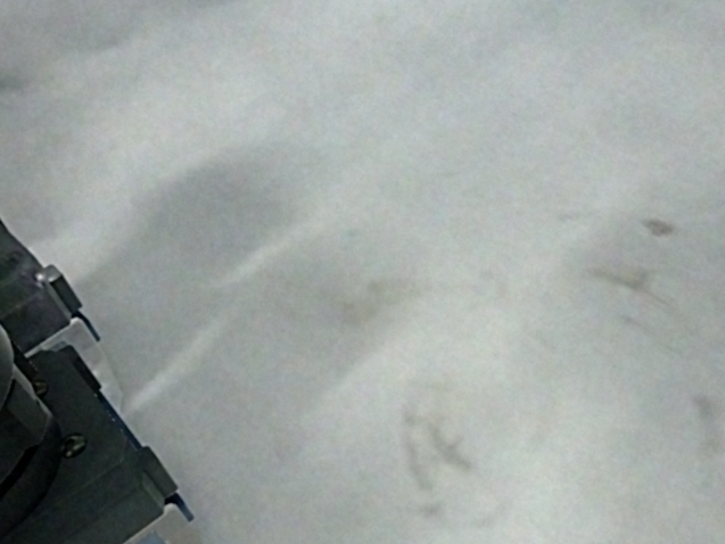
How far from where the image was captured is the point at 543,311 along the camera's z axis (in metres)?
0.162

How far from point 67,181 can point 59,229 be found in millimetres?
19

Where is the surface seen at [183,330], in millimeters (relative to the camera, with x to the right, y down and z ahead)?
(-39, 13, 172)

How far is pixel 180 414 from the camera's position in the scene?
157mm

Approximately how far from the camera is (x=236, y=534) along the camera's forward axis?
0.451 ft

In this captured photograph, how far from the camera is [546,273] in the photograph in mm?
169

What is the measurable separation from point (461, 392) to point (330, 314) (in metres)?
0.036

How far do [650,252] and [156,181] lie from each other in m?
0.129

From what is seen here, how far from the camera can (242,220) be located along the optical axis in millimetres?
195

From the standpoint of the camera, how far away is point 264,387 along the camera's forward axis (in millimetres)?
159

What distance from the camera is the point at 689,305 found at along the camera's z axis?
0.516ft

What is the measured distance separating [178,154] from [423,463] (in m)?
0.119

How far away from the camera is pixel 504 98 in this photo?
21.7cm

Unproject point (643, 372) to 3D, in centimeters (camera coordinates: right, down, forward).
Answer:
(5.9, 2.1, 14.7)

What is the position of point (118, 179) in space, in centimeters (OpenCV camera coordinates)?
(-6.3, -2.4, 21.2)

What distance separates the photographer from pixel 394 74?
23.1 centimetres
